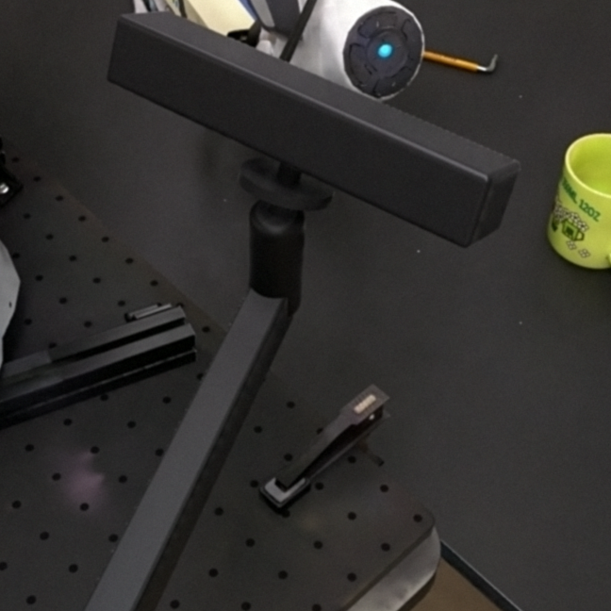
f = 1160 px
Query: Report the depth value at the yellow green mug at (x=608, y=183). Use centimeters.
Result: 109.6 centimetres.
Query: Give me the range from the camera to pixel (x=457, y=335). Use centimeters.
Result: 102.0 centimetres.
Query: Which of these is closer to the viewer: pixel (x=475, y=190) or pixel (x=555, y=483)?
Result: Pixel (x=475, y=190).
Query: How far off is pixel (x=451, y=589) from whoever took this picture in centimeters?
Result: 169.2 centimetres.
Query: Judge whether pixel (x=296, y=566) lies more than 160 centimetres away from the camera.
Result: Nope.
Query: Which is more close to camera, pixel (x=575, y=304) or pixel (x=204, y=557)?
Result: Pixel (x=204, y=557).
